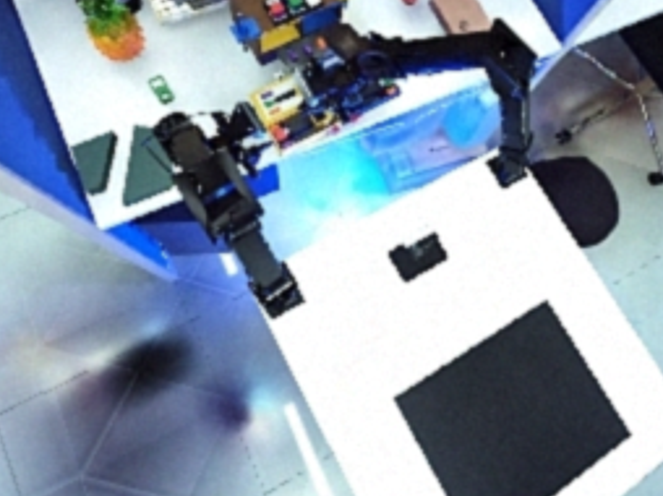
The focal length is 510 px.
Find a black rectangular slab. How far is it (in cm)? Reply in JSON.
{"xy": [497, 413], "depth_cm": 103.8}
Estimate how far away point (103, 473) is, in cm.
156.4
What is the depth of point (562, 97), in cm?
220.7
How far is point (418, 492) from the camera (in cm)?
99.5
